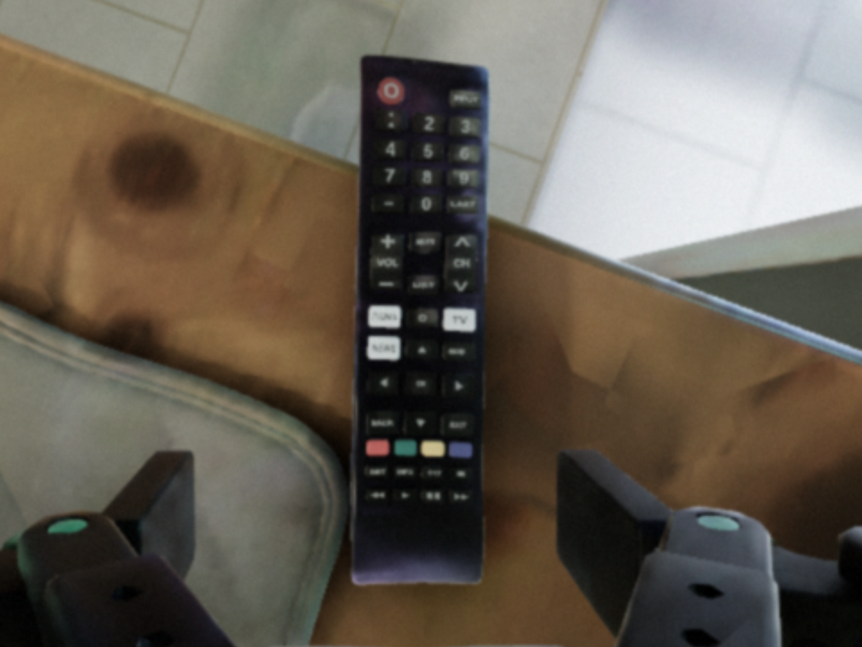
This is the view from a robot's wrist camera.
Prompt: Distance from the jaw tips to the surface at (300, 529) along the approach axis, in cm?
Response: Around 9.3 cm to go.

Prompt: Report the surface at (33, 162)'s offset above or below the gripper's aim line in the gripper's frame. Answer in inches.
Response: In the gripper frame, the vertical correction needed to align with the surface at (33, 162) is 3.1 in up.

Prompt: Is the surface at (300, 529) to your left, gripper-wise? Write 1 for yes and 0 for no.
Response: 1

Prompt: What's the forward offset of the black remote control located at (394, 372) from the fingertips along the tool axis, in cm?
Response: Something like 8.4 cm.

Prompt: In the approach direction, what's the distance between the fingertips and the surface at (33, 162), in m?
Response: Around 0.116 m to go.

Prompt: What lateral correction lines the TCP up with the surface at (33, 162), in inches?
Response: Approximately 4.7 in to the left.

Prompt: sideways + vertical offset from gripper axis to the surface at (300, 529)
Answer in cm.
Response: It's 2.1 cm to the left and 4.6 cm down.

